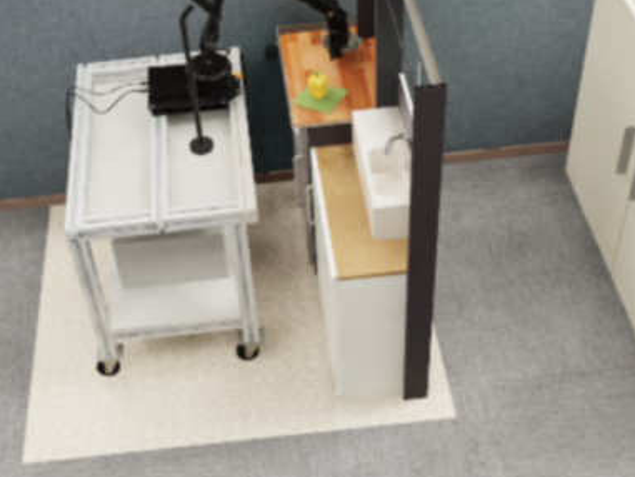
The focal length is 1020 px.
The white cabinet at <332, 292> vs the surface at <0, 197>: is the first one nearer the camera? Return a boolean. True
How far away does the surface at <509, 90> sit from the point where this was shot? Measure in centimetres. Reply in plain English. From where the picture was taken, the surface at <509, 90> is about 305 cm away.
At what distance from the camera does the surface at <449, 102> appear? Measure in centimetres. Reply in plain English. The distance from the camera to the surface at <449, 102> comes out to 305 cm.
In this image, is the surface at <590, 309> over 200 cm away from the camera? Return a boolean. True
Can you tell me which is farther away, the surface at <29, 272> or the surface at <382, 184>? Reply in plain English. In terms of distance to the camera, between the surface at <29, 272> and the surface at <382, 184> the larger belongs to the surface at <29, 272>.
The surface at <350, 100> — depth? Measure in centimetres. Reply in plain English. The photo places the surface at <350, 100> at a depth of 257 cm.
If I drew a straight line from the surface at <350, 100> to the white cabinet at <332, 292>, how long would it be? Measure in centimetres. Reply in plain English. The actual distance between the surface at <350, 100> and the white cabinet at <332, 292> is close to 55 cm.
